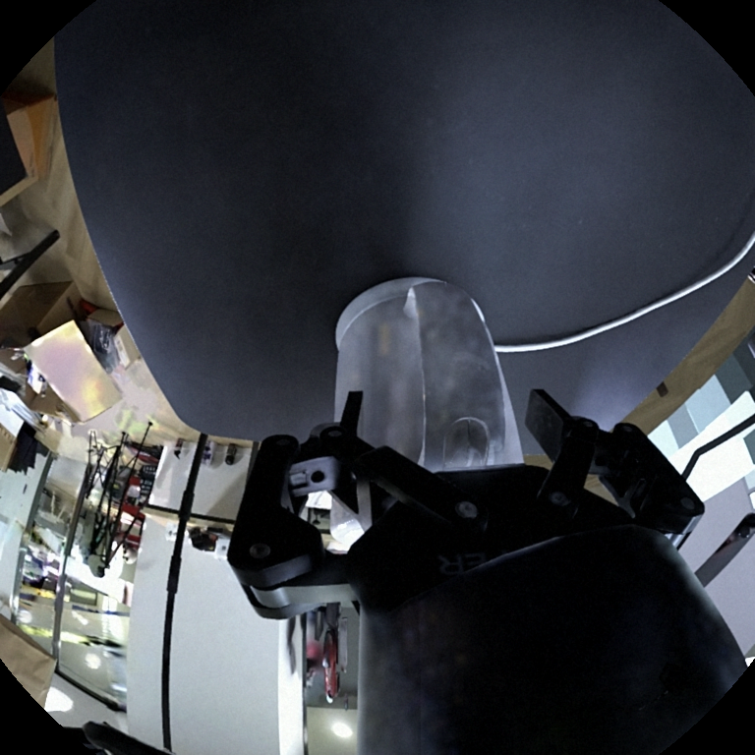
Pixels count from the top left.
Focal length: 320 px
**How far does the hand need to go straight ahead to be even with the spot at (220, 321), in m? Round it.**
0.12 metres

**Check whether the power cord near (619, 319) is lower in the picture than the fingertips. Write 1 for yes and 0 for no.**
0

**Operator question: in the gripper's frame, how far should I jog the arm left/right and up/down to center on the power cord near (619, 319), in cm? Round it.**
21 centimetres to the right / 3 centimetres up

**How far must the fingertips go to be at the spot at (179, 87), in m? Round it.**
0.25 metres

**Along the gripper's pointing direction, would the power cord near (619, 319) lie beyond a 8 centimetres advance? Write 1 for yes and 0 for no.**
1

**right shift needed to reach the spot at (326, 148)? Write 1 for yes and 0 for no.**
0

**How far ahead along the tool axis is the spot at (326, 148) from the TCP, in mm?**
47 millimetres

